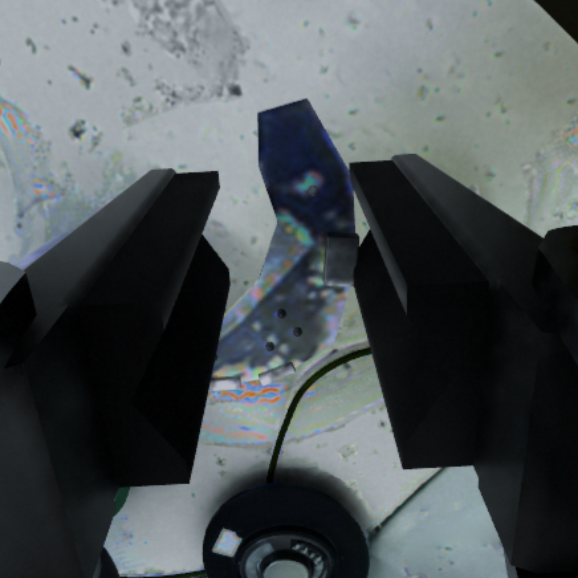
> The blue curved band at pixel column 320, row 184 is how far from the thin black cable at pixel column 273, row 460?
7.0 inches
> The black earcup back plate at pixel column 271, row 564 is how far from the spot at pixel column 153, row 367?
8.6 inches
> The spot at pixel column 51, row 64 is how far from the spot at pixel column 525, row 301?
7.3 inches
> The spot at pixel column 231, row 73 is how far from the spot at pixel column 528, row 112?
3.9 inches
